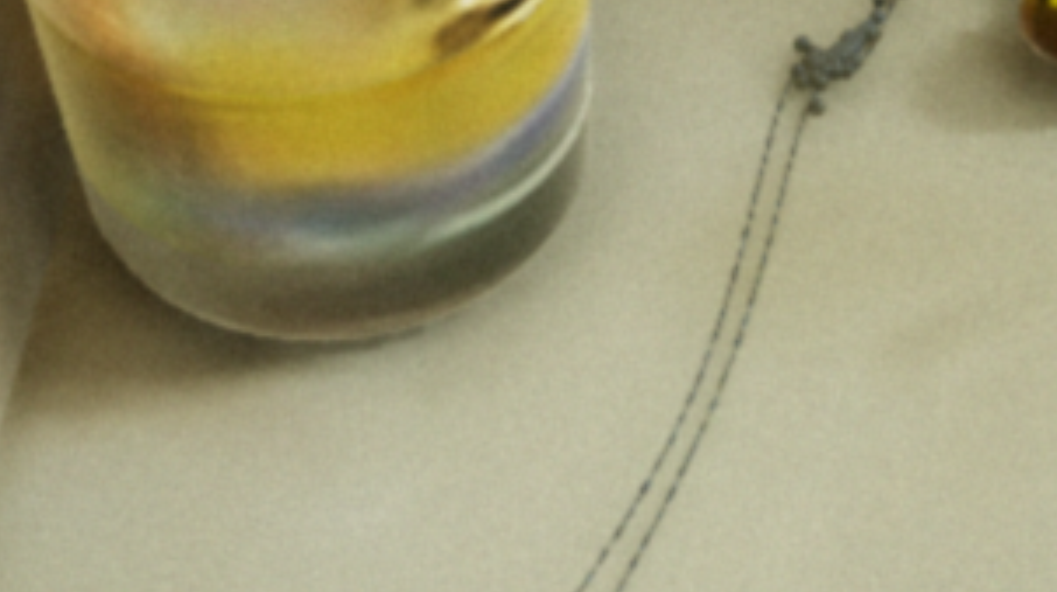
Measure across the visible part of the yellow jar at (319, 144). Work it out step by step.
True size ≈ 5.9 cm
Edges: (81, 174), (590, 111)
Apparent size = √((590 - 81)² + (174 - 111)²) = 513 px
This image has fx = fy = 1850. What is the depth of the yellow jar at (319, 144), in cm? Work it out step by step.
Depth = focal length · true size / apparent size = 1850 · 5.9 / 513 = 21.3 cm
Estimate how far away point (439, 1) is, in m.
0.182
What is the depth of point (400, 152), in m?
0.194
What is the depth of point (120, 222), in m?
0.212
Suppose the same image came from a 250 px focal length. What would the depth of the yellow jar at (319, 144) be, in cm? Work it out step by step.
Depth = focal length · true size / apparent size = 250 · 5.9 / 513 = 2.9 cm
